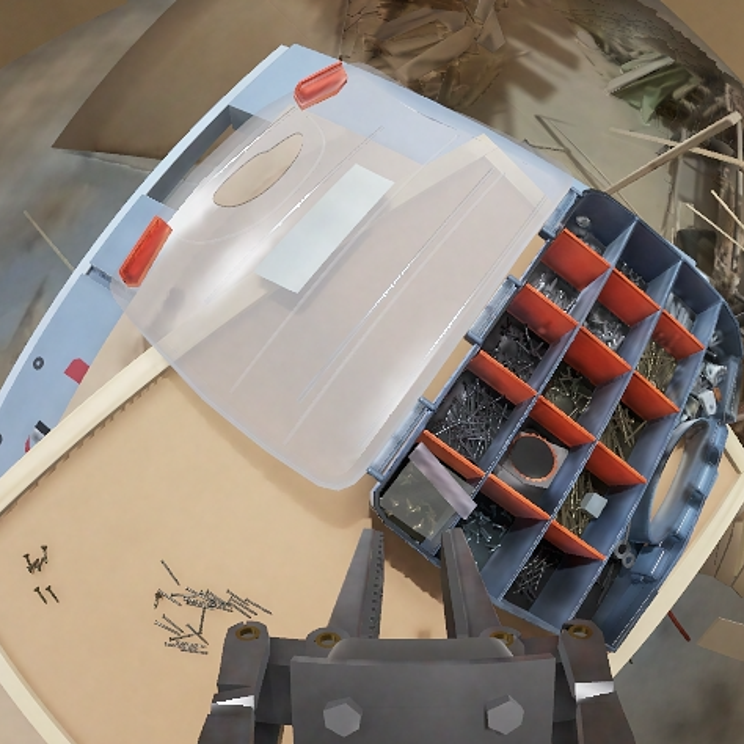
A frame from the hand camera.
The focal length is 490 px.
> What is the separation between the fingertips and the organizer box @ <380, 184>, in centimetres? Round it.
28 centimetres
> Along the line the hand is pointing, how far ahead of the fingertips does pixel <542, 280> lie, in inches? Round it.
8 inches
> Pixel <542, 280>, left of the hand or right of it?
right
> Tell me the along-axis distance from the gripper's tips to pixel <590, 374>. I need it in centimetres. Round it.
18 centimetres
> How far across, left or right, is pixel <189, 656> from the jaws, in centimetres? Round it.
left by 15 centimetres
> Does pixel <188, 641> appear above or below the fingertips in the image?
below
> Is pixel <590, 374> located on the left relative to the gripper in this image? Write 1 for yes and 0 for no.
0
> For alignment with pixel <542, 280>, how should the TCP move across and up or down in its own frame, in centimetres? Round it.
right by 10 centimetres, up by 11 centimetres
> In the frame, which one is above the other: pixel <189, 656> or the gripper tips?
the gripper tips
